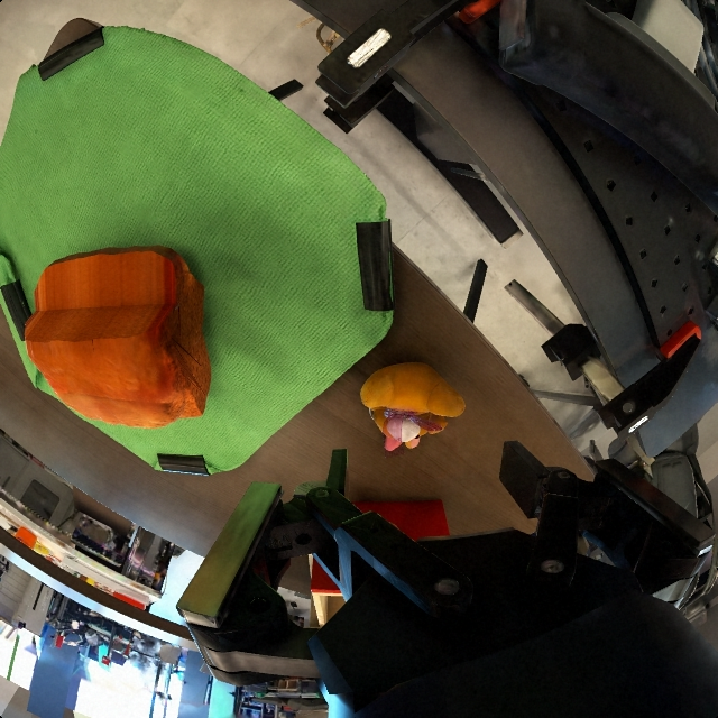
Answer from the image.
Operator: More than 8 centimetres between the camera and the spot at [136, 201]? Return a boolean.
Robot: true
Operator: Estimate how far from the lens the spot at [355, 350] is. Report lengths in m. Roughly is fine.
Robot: 0.20 metres
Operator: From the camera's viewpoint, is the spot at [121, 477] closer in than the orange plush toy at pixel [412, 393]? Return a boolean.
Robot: false
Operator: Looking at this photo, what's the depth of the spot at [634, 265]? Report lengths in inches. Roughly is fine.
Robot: 6 inches
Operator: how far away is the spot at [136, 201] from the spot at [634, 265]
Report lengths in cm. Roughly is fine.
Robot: 29 centimetres
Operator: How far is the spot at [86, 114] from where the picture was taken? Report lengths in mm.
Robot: 116 millimetres
